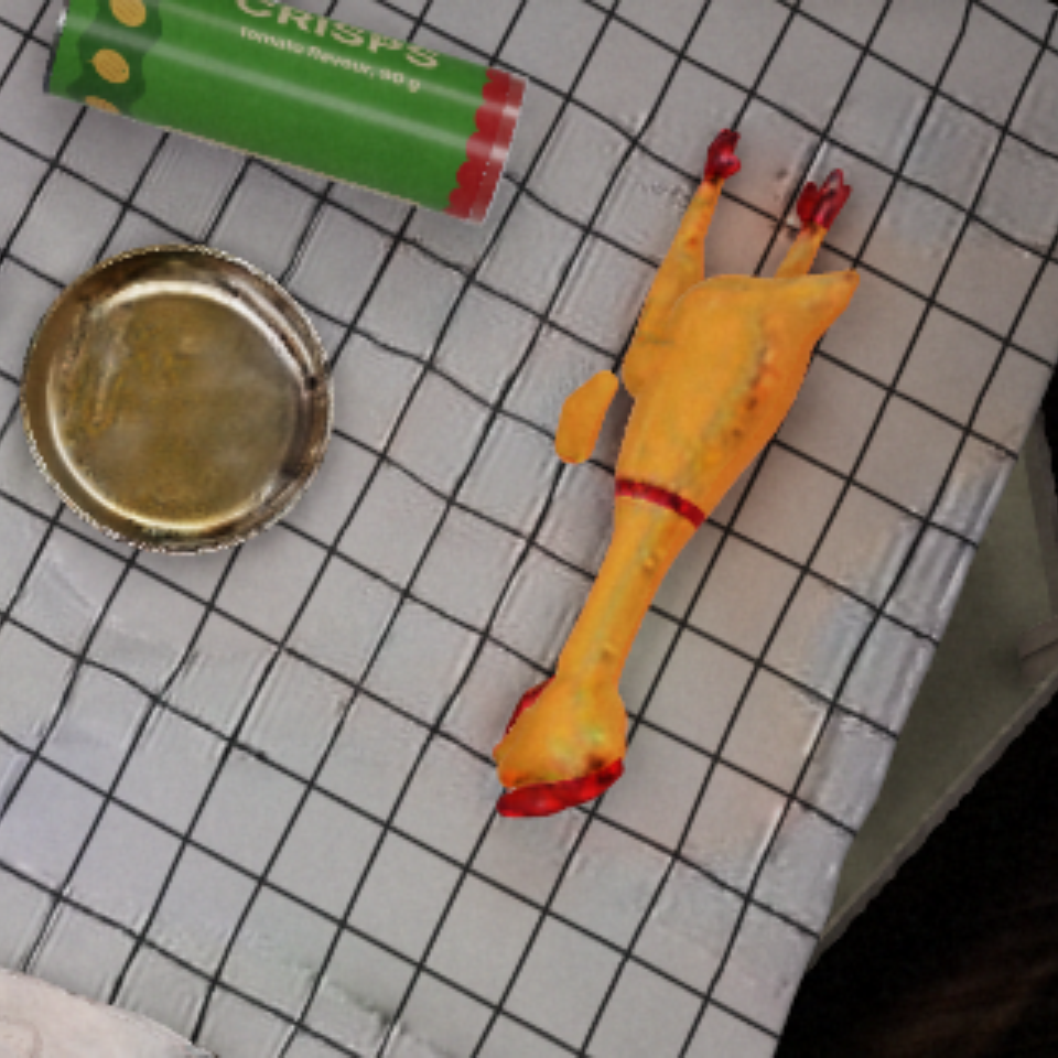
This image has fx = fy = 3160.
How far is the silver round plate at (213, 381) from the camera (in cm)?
140.3
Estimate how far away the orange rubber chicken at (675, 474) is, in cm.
138.8
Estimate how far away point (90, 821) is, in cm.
137.2
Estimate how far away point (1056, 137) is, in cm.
147.8
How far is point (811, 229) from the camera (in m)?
1.445
